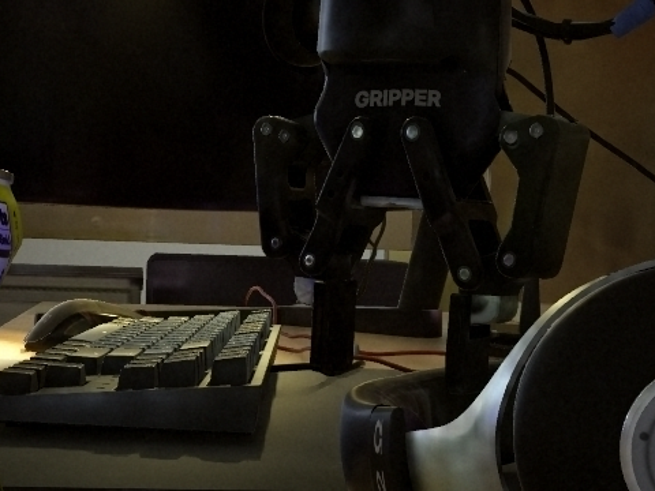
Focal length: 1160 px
Tell me the distance from the viewpoint to the spot at (163, 237). Answer in a sentence. Answer: In camera coordinates, the spot at (163, 237) has a depth of 2163 mm.
Tell me the distance from the viewpoint to the spot at (269, 311). Answer in a sentence. Answer: In camera coordinates, the spot at (269, 311) has a depth of 871 mm.
Tell me the distance from the viewpoint to the spot at (167, 450). Answer in a sentence. Answer: In camera coordinates, the spot at (167, 450) has a depth of 512 mm.
Tell me the distance from the viewpoint to the spot at (635, 235). Answer in a sentence. Answer: In camera coordinates, the spot at (635, 235) has a depth of 1584 mm.
Tell me the distance from the viewpoint to the spot at (122, 191). Answer in a sentence. Answer: In camera coordinates, the spot at (122, 191) has a depth of 1197 mm.
Tell me the distance from the viewpoint to the spot at (154, 122). Answer in a sentence. Answer: In camera coordinates, the spot at (154, 122) has a depth of 1190 mm.
How far away does the spot at (378, 396) sit from the point where this was shot? Answer in a sentence. Answer: Judging by eye, the spot at (378, 396) is 411 mm from the camera.
